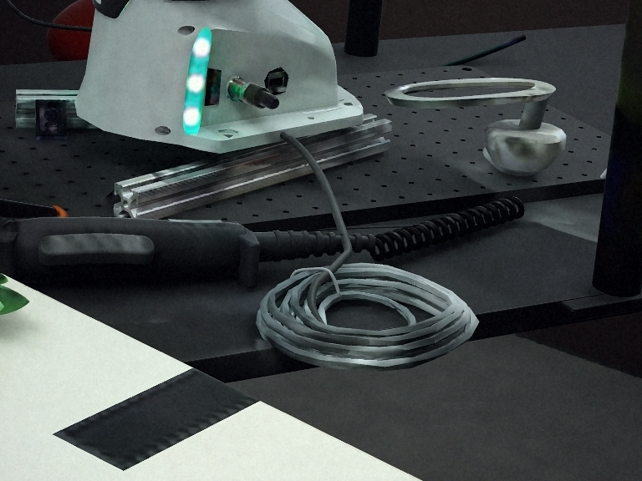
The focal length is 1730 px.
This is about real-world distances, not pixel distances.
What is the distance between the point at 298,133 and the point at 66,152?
0.186 meters

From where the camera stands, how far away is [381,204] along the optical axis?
130.1 cm

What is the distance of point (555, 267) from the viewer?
1.249 meters

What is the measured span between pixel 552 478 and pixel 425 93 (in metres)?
1.010

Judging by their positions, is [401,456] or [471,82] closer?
[471,82]

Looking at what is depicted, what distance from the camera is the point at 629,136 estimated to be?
116.5 centimetres

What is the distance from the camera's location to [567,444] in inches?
99.81

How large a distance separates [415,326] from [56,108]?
1.411ft

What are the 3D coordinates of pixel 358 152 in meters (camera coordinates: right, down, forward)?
(0.030, -0.070, 1.377)

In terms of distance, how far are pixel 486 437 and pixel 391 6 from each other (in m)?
0.751

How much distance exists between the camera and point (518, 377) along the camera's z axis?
8.958ft

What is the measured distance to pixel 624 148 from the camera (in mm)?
1170

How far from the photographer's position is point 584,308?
1189 millimetres

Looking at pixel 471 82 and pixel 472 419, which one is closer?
pixel 471 82

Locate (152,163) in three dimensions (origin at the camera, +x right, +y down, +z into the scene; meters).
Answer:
(-0.131, -0.060, 1.338)

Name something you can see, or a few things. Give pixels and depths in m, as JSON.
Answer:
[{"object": "grey cord", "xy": [310, 161], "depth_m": 1.271}]

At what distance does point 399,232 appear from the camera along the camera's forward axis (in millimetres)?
1227
